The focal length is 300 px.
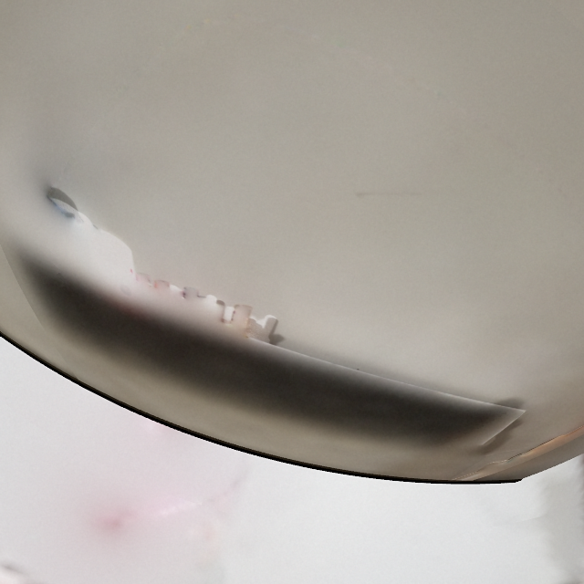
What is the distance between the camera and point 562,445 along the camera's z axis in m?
0.69

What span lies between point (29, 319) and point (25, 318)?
0.03 metres

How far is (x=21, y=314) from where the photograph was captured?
0.65 metres

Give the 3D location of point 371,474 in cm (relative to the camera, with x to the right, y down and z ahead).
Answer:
(31.8, 73.0, 100.7)

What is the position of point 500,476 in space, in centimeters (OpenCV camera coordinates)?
(102.3, 90.7, 101.1)

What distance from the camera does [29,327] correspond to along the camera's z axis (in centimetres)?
69.4

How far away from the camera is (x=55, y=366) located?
0.90 meters

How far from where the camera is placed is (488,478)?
1.03m

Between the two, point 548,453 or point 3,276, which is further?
point 548,453

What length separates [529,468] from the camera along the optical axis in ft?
3.00

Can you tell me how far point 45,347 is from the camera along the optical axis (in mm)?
776

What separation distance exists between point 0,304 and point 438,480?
72.83 inches

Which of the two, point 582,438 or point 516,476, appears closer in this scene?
point 582,438

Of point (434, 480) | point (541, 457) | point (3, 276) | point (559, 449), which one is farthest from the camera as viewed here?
point (434, 480)

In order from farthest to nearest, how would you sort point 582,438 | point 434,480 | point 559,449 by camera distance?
point 434,480, point 559,449, point 582,438

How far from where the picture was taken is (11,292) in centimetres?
56.4

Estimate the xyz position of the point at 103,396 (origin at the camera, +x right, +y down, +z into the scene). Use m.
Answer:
(-0.724, 0.401, 0.939)

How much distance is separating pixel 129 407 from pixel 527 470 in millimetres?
1803

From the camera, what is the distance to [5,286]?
55.5 cm

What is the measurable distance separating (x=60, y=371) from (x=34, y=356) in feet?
0.54

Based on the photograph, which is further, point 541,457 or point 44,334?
point 541,457

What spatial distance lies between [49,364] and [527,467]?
213.2 centimetres

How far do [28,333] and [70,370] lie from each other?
209mm
